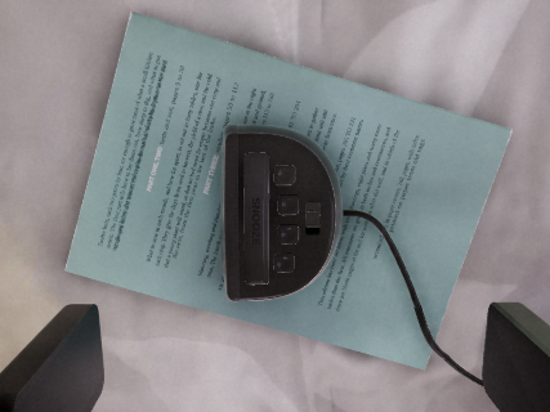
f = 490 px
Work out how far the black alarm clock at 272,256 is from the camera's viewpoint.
Maybe 25.8 cm.
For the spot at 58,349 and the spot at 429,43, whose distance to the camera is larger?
The farther one is the spot at 429,43.
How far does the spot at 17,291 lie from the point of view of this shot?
About 30.8 cm.
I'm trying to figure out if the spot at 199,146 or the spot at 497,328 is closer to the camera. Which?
The spot at 497,328 sits closer.
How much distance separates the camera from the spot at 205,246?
I'd say 30.0 cm.
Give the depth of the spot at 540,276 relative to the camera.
The depth is 35.7 cm.
